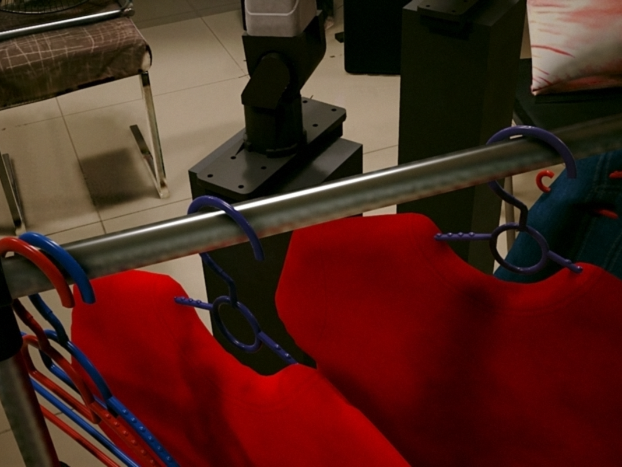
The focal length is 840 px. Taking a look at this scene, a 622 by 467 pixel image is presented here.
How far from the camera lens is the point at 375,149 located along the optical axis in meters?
2.344

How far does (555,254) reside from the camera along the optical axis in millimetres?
590

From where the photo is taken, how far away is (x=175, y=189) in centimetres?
222.3

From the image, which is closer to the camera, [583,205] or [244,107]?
[583,205]

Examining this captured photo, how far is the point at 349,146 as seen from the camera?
37.24 inches

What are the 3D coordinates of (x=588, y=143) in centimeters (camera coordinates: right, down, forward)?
(18.2, -5.9, 55.4)

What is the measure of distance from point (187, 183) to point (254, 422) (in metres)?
1.723

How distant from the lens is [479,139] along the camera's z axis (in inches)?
51.07

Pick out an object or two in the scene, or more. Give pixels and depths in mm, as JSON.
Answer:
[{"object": "indigo hanger", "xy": [204, 306], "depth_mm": 563}, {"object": "chair", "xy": [92, 63], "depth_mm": 1884}, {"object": "purple hanger", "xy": [569, 265], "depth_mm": 588}]

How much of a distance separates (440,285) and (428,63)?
700mm

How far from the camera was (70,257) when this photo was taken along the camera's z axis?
46.1cm

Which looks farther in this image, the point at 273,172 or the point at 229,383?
the point at 273,172

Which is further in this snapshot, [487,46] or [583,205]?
[487,46]

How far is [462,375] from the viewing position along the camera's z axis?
685mm

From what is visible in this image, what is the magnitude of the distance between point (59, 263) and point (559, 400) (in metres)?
0.394

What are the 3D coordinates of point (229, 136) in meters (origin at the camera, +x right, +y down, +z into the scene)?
(-0.234, -0.281, 2.429)

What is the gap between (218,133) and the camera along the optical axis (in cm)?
244.2

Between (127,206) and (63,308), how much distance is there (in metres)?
0.390
